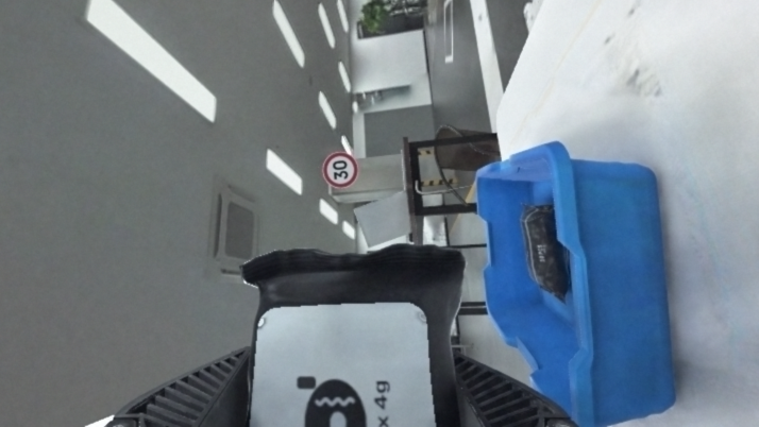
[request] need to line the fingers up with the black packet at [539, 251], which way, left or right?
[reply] right
